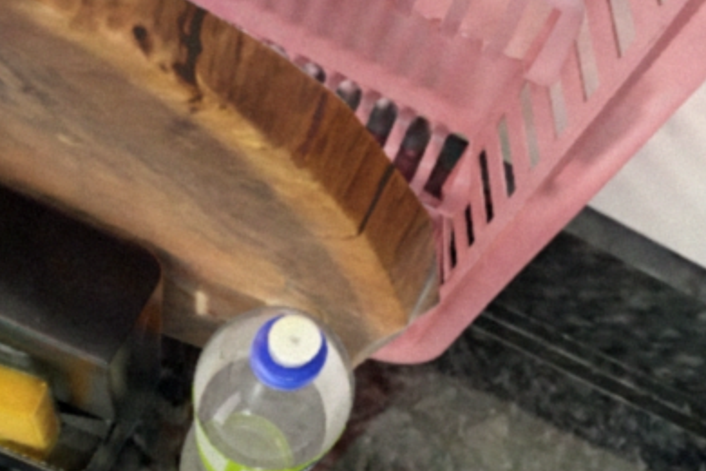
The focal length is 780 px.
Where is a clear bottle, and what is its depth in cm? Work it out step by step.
Position in the image: (250, 442)
Opposite edges: (193, 405), (343, 429)
Apparent size = sqrt((343 - 193)^2 + (429 - 405)^2) = 152 px
Physical size: about 5.7 cm
Depth = focal length * physical size / apparent size = 780 * 5.7 / 152 = 29.2 cm
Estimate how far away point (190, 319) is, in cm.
42.8
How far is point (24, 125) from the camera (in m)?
0.282
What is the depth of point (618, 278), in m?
0.478
